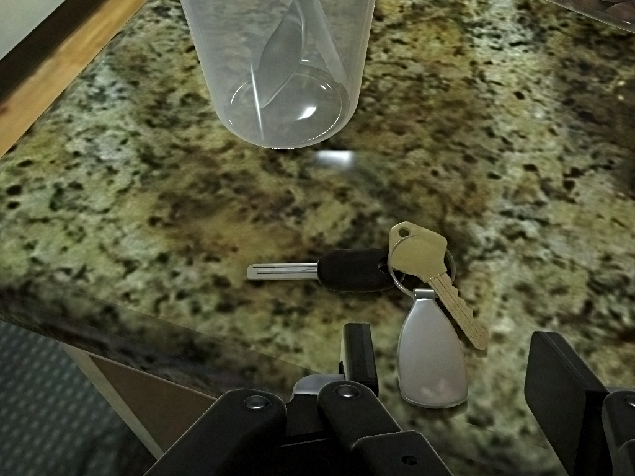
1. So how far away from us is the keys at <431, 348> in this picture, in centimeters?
About 21 cm
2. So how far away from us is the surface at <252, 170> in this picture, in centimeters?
About 27 cm
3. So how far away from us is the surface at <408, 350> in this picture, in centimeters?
About 21 cm
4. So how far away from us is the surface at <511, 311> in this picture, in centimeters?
About 22 cm
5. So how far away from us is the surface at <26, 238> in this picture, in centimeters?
About 24 cm
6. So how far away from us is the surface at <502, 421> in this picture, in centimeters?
About 20 cm
